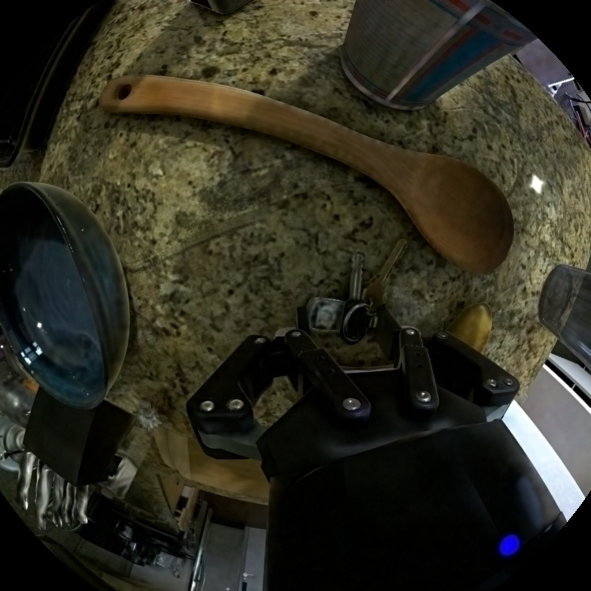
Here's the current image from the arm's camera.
- Compute the depth of the dark blue bowl located at (62, 290) in camera coordinates.
(1) 6.1 inches
(2) 13.2 inches
(3) 28.6 inches
- 1
- Give me the depth of the keys located at (352, 320).
(1) 6.2 inches
(2) 12.8 inches
- 1
- Work out how far the point at (395, 480) is from the dark blue bowl located at (62, 290).
(1) 10.6 inches
(2) 6.4 inches
- 1
- How far is the wooden spoon located at (452, 214) from me, looking through this camera?
(1) 9.3 inches
(2) 1.6 inches
(3) 2.8 inches
(4) 5.1 inches
- 4
- What distance separates the point at (276, 53) from the camera?
(1) 8.3 inches
(2) 4.1 inches
- 2
- Find the distance between the point at (385, 45) and the camera.
(1) 1.1 inches
(2) 3.7 inches
(3) 2.4 inches
(4) 1.6 inches
- 3
- How far is the point at (173, 451) from the wooden spoon located at (452, 214)?
(1) 4.7 inches
(2) 10.0 inches
(3) 21.6 inches
- 3
